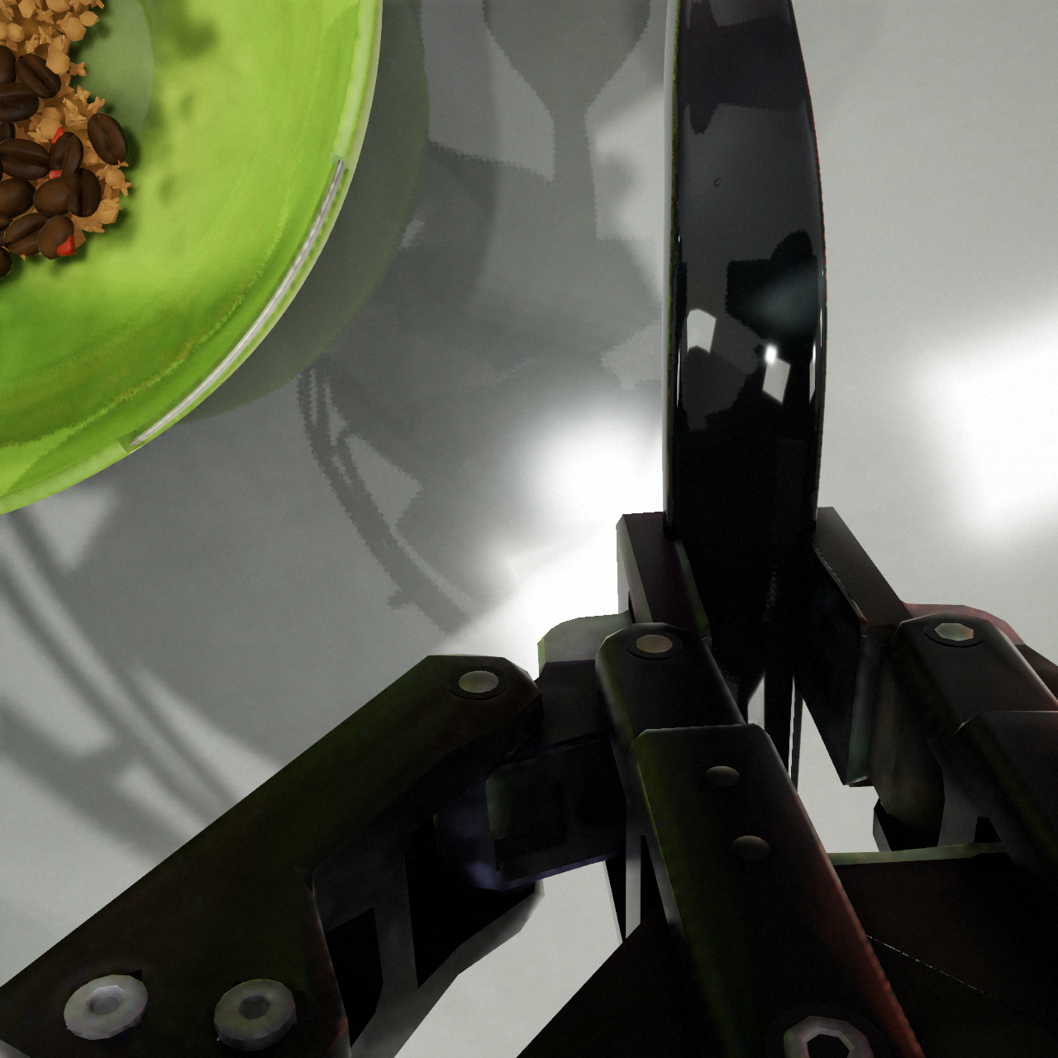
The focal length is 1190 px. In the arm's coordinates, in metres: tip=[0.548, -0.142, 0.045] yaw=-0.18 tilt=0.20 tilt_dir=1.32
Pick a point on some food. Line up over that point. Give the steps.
Food: pixel (90, 161)
Where the gripper would land: (618, 450)
Error right in the picture ~ -0.121 m
Error up in the picture ~ 0.072 m
Picture right, in the arm's axes = (cos(yaw), sin(yaw)) = (cos(-0.18), sin(-0.18)) = (0.984, -0.179)
Picture up, in the arm's axes = (-sin(yaw), cos(yaw)) = (0.179, 0.984)
Move = error right * picture right + error up * picture up = -0.121 * (0.984, -0.179) + 0.072 * (0.179, 0.984) = (-0.106, 0.093) m
New position = tip + move = (0.548, -0.142) + (-0.106, 0.093) = (0.442, -0.049) m
Length of the move = sqrt((-0.106)**2 + 0.093**2) = 0.141 m
Lined up to begin with (within 0.02 m)? 0.141 >= 0.02, so no
